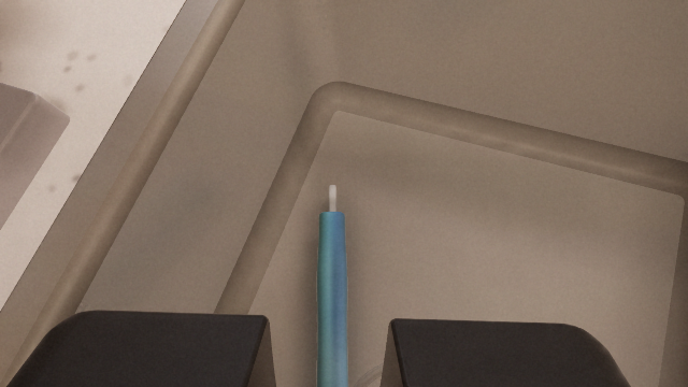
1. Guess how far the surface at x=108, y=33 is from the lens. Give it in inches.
5.9 in.
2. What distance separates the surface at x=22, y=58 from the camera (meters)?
0.149 m or so.
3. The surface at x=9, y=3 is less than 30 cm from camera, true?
Yes
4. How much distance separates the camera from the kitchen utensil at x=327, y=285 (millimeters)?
About 163 mm.
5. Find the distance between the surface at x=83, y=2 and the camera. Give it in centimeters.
About 15.5 cm.
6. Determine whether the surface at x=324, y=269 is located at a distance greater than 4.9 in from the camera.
Yes
